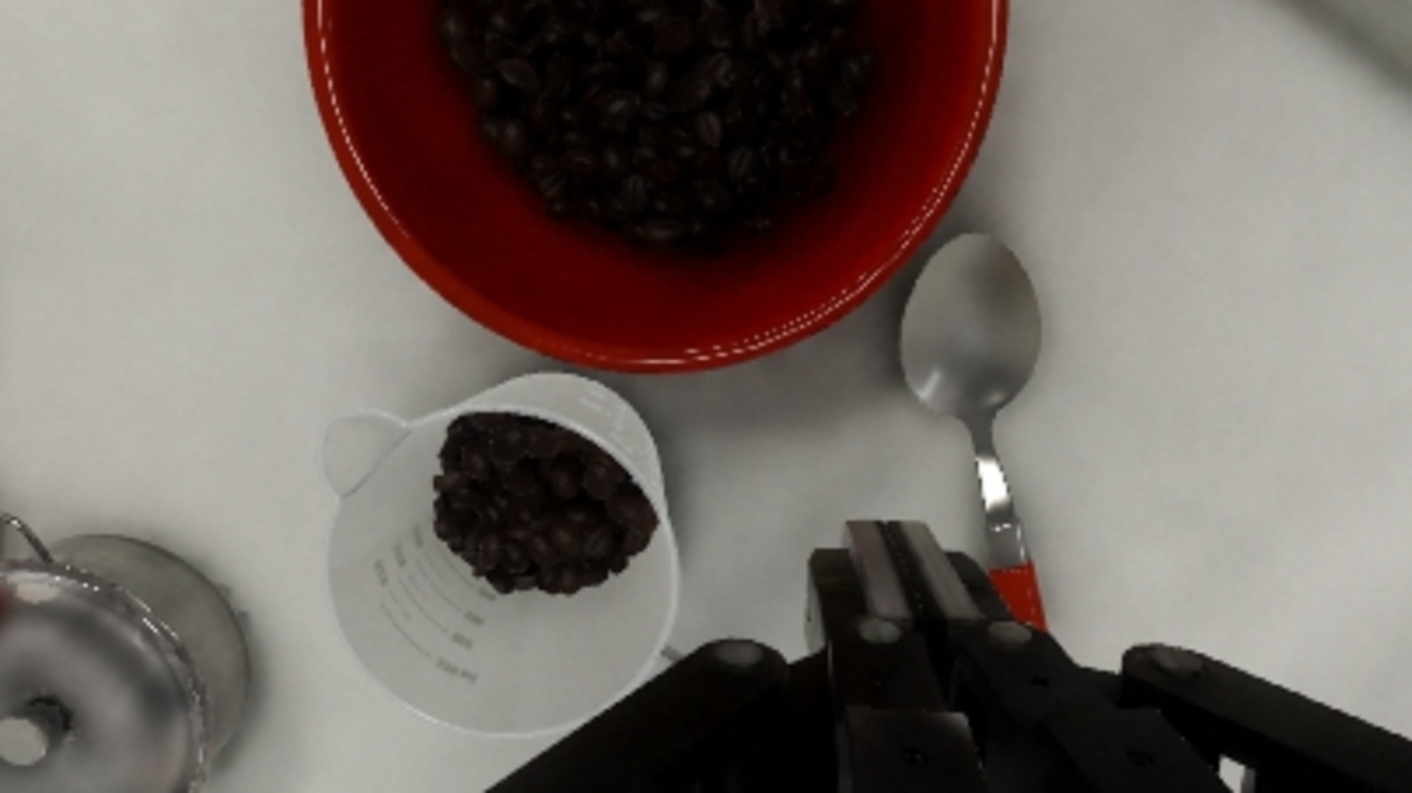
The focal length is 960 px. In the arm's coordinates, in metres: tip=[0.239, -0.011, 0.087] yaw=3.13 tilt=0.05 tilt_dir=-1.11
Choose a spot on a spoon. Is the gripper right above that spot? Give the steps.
Spoon: pixel (945, 326)
Going straight down, the gripper lands at: (808, 402)
Gap right in the picture: about 0.039 m
Gap up in the picture: about 0.024 m
Picture right, in the arm's axes = (cos(yaw), sin(yaw)) = (cos(3.13), sin(3.13)) = (-1.000, 0.012)
Picture up, in the arm's axes = (-sin(yaw), cos(yaw)) = (-0.012, -1.000)
Move = gap right * picture right + gap up * picture up = 0.039 * (-1.000, 0.012) + 0.024 * (-0.012, -1.000) = (-0.039, -0.024) m
Target = tip + move = (0.239, -0.011) + (-0.039, -0.024) = (0.200, -0.035) m
Distance to move = sqrt((-0.039)^2 + (-0.024)^2) = 0.046 m
Lined up (within 0.02 m)? 0.046 >= 0.02, so no
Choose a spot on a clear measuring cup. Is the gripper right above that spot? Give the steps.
Clear measuring cup: pixel (452, 560)
Going straight down, the gripper lands at: (808, 402)
Gap right in the picture: about -0.107 m
Gap up in the picture: about -0.042 m
Picture right, in the arm's axes = (cos(yaw), sin(yaw)) = (cos(3.13), sin(3.13)) = (-1.000, 0.012)
Picture up, in the arm's axes = (-sin(yaw), cos(yaw)) = (-0.012, -1.000)
Move = gap right * picture right + gap up * picture up = -0.107 * (-1.000, 0.012) + (-0.042) * (-0.012, -1.000) = (0.108, 0.041) m
Target = tip + move = (0.239, -0.011) + (0.108, 0.041) = (0.347, 0.030) m
Distance to move = sqrt(0.108^2 + 0.041^2) = 0.116 m
Lined up (within 0.02 m)? 0.116 >= 0.02, so no
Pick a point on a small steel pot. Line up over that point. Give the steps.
Small steel pot: pixel (214, 644)
Going straight down, the gripper lands at: (808, 402)
Gap right in the picture: about -0.184 m
Gap up in the picture: about -0.073 m
Picture right, in the arm's axes = (cos(yaw), sin(yaw)) = (cos(3.13), sin(3.13)) = (-1.000, 0.012)
Picture up, in the arm's axes = (-sin(yaw), cos(yaw)) = (-0.012, -1.000)
Move = gap right * picture right + gap up * picture up = -0.184 * (-1.000, 0.012) + (-0.073) * (-0.012, -1.000) = (0.185, 0.071) m
Target = tip + move = (0.239, -0.011) + (0.185, 0.071) = (0.424, 0.060) m
Distance to move = sqrt(0.185^2 + 0.071^2) = 0.198 m
Already lined up (within 0.02 m)? 0.198 >= 0.02, so no
